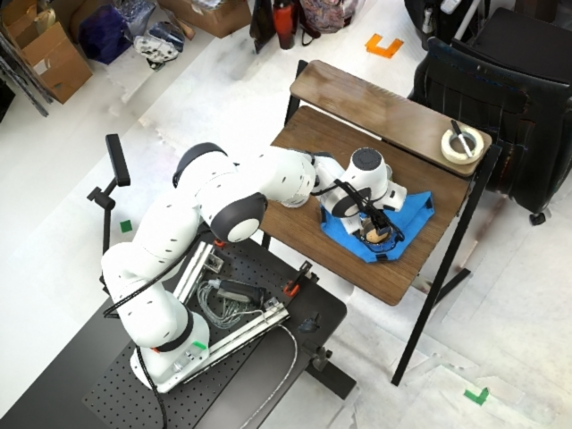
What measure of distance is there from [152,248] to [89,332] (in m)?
0.72

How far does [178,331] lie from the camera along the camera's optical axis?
62.01 inches

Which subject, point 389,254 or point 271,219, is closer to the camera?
point 389,254

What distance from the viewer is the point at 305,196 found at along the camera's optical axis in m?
1.39

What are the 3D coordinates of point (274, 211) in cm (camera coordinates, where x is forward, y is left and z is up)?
(202.4, 3.4, 1.0)

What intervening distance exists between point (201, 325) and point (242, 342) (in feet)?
0.39

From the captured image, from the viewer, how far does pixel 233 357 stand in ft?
5.76

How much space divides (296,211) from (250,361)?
0.49 m

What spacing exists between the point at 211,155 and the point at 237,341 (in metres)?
0.63

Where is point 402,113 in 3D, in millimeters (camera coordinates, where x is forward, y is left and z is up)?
(1952, -346, 301)

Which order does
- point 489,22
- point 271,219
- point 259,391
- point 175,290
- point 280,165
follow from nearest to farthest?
point 280,165
point 259,391
point 175,290
point 271,219
point 489,22

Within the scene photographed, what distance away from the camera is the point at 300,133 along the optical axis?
2.14m

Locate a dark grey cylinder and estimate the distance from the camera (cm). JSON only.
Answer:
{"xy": [247, 292], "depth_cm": 177.9}

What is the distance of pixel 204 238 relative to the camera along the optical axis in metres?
1.95

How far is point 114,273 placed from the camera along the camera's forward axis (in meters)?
1.41

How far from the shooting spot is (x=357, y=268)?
1.89 m

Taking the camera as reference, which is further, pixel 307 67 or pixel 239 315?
pixel 307 67

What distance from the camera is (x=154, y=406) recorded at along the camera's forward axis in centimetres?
173.3

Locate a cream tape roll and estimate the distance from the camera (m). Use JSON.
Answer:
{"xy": [474, 137], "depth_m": 1.845}
